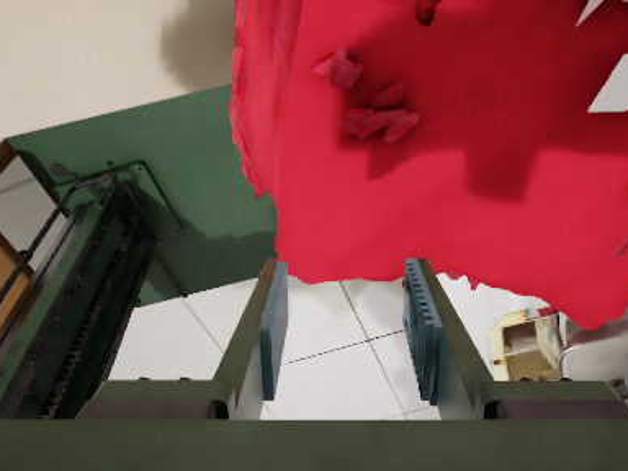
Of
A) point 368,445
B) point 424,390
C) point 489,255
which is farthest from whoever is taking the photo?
point 489,255

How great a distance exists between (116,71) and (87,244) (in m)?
0.295

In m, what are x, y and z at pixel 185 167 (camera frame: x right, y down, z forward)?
(-0.240, -0.127, 0.983)

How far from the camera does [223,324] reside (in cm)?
161.0

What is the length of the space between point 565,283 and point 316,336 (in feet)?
4.469

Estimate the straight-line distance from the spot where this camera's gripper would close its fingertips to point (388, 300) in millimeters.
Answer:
1406

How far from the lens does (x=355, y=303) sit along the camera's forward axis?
1564mm

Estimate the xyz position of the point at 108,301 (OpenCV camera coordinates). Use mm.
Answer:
(-342, 111, 882)

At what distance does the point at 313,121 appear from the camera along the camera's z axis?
27.3cm

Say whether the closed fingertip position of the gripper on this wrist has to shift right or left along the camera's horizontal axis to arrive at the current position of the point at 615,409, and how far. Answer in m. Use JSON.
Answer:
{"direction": "right", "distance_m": 0.042}

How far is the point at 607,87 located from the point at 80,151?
92.5 cm

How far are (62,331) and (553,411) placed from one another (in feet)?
2.575

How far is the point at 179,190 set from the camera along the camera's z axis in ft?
3.324

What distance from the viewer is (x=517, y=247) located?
30.7 centimetres

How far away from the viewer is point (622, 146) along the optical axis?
0.255 metres

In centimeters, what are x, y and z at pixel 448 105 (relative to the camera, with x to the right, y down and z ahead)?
(6.9, -6.6, 26.2)

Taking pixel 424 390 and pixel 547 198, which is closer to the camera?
pixel 424 390

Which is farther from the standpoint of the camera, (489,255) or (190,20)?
(190,20)

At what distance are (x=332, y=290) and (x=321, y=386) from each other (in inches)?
18.18

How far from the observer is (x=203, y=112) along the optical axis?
36.08 inches

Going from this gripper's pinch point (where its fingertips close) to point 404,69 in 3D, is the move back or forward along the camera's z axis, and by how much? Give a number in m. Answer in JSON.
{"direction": "forward", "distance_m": 0.081}

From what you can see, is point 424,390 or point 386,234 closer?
point 424,390

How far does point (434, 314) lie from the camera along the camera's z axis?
138mm

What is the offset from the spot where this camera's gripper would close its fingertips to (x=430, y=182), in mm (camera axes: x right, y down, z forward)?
(52, -48, 101)

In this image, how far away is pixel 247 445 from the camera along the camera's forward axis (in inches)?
3.18

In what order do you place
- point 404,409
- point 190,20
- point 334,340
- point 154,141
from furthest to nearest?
point 404,409 > point 334,340 > point 154,141 > point 190,20

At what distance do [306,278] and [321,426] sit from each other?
23.1 cm
